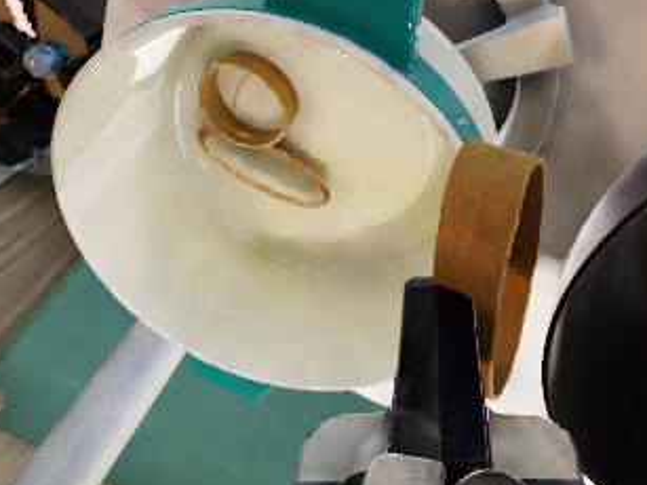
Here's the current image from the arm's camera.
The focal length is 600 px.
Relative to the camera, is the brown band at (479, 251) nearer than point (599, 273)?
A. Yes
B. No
A

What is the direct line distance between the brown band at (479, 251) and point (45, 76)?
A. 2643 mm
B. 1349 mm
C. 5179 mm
B

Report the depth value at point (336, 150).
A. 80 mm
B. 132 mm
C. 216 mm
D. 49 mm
C

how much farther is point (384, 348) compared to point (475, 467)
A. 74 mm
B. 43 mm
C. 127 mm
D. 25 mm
C

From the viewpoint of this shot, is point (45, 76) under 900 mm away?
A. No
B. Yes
A

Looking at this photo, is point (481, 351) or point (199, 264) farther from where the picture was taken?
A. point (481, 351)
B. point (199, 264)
B

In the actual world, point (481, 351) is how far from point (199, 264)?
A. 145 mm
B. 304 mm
A

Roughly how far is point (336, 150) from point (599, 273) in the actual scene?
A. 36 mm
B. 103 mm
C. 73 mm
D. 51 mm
B

